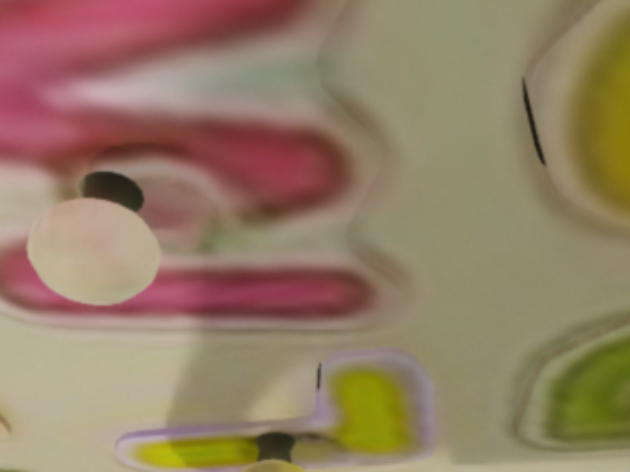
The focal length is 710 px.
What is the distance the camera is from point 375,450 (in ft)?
0.32

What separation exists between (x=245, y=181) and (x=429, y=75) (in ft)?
0.06

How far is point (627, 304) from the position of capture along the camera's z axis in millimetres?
74

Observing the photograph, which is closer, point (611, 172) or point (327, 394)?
point (611, 172)

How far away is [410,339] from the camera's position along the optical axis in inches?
3.13

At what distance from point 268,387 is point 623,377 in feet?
0.14

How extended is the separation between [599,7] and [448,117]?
1.3cm

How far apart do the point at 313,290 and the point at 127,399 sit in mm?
34

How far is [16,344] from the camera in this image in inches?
3.18

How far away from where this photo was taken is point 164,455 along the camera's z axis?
10.0cm

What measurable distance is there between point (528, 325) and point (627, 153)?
0.084 ft

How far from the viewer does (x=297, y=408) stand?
91 mm

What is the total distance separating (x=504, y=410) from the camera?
9.1 cm

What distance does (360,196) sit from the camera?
6.2cm

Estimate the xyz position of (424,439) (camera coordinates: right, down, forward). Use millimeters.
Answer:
(15, 28, 96)

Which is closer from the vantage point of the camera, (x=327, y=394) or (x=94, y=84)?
(x=94, y=84)

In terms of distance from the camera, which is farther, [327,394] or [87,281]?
[327,394]

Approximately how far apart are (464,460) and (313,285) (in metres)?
0.05

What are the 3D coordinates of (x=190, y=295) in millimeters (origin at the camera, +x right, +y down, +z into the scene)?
(-13, 6, 72)

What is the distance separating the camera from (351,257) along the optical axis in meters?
0.07

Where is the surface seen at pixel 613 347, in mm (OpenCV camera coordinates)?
(33, 12, 79)
